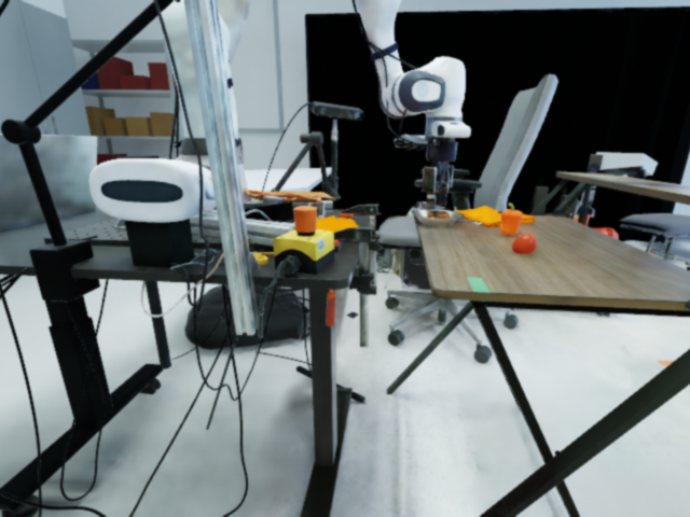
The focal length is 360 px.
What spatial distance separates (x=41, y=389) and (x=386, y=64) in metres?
1.65

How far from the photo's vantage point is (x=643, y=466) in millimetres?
1025

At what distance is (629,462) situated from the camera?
3.412 feet

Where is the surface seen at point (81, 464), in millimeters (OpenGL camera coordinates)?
(-765, -602, -1085)

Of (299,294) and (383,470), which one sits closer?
(383,470)

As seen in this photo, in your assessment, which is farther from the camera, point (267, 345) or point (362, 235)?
point (267, 345)

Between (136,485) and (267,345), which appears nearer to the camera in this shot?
(136,485)

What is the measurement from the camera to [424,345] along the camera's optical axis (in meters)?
1.65

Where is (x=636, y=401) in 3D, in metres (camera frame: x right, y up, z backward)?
(0.435, -0.213, -0.519)

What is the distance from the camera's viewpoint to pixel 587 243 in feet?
2.51

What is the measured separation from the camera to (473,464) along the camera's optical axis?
104.8cm

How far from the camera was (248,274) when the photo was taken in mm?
566

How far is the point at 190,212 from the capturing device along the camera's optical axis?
567 mm

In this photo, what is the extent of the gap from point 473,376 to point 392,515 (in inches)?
26.25

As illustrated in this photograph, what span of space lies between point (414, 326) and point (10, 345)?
1.86m

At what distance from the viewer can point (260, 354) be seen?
1.59m

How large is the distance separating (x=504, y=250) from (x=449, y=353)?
97.3 cm
